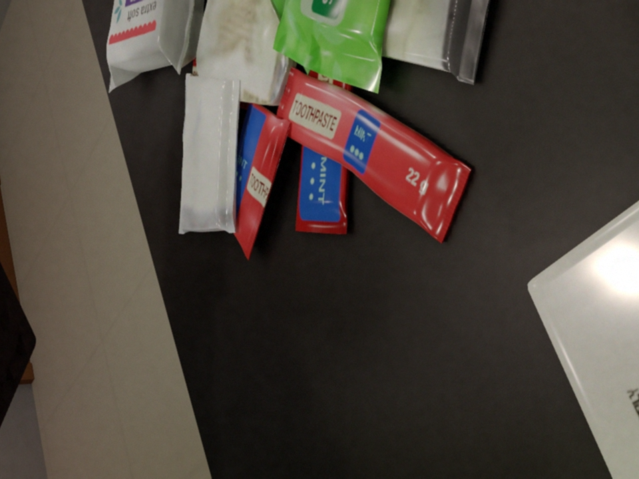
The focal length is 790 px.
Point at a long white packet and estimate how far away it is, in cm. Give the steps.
Position in the image: (204, 208)
Edge pixels: (207, 231), (212, 77)
Span in the image = √((212 − 207)² + (231 − 77)²) = 154 px
Real span ≈ 10.0 cm
Depth = focal length × real span ÷ span in the image = 790 × 10.0 ÷ 154 = 51.3 cm
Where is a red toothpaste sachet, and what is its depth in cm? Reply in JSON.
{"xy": [395, 174], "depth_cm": 38.4}
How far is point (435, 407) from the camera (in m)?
0.37
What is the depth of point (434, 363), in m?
0.37
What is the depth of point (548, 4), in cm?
33.2
